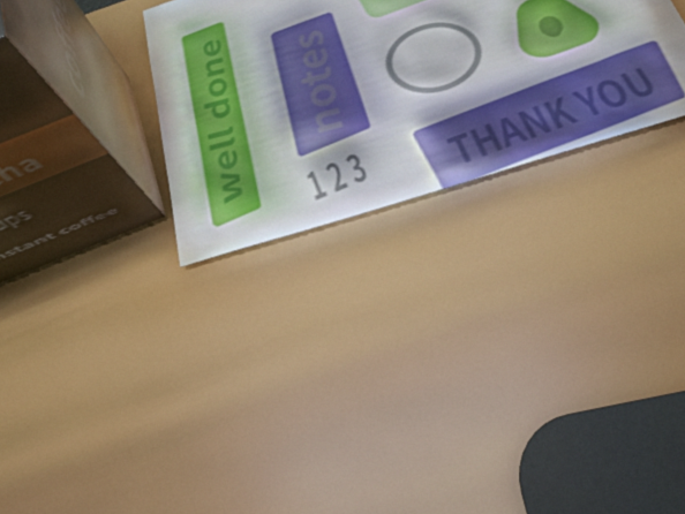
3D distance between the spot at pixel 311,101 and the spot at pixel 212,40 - 54 mm
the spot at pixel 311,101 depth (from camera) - 250 mm
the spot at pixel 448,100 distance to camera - 241 mm
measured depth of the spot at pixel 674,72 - 230 mm
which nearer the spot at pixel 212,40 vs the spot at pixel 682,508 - the spot at pixel 682,508
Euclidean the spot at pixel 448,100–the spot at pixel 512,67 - 27 mm
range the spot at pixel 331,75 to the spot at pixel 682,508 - 184 mm
